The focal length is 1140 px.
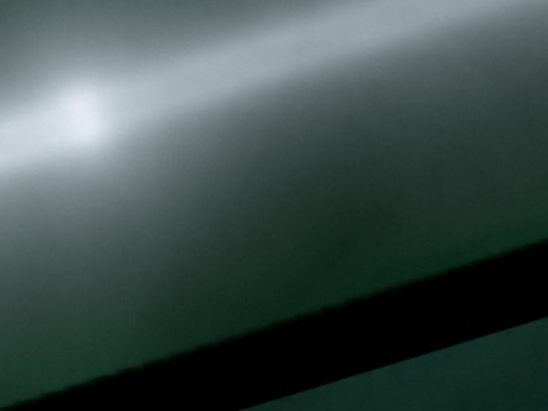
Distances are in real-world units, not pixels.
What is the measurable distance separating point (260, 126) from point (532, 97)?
28mm

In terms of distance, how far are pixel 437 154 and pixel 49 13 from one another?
42mm

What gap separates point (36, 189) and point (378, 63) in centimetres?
3.7

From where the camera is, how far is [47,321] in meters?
0.12

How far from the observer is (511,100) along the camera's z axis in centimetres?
11.9

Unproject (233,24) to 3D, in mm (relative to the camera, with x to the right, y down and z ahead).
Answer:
(-4, -18, 113)

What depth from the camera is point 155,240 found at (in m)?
0.12

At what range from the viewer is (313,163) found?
0.12 meters

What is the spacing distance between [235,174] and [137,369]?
0.081 ft

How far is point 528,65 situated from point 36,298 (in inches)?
2.22

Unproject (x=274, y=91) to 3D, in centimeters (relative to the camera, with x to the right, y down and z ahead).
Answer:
(0.0, -1.2, 11.6)

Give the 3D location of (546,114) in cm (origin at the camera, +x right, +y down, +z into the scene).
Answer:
(2.8, -0.9, 12.0)

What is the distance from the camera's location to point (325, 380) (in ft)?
0.38

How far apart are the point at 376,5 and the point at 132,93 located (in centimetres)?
2.6

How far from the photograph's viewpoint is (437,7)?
115 mm

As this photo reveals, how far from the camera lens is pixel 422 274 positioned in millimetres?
124

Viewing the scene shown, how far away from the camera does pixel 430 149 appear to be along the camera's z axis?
120 millimetres

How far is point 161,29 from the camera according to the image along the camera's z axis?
0.11 metres
